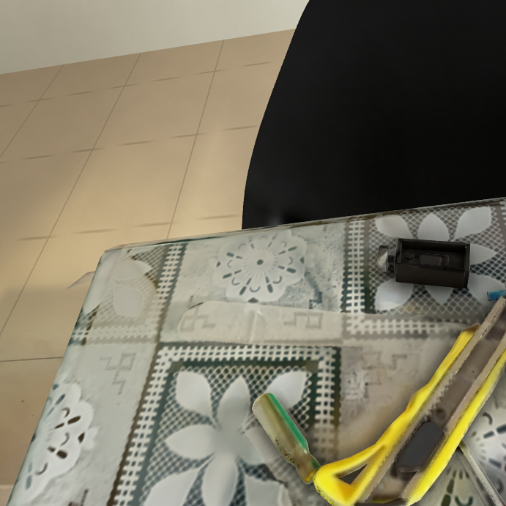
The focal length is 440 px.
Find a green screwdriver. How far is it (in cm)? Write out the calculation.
Location: (275, 418)
Opposite edges: (276, 445), (299, 430)
Span in pixels = √((299 − 276)² + (445 − 430)²) = 27 px
Actual span ≈ 1.6 cm
Depth = focal length × actual span ÷ span in pixels = 440 × 1.6 ÷ 27 = 26.1 cm
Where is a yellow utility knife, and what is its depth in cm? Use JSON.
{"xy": [405, 442], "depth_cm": 24.6}
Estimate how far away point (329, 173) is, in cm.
72.9
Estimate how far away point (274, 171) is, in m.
0.647
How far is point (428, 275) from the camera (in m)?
0.312
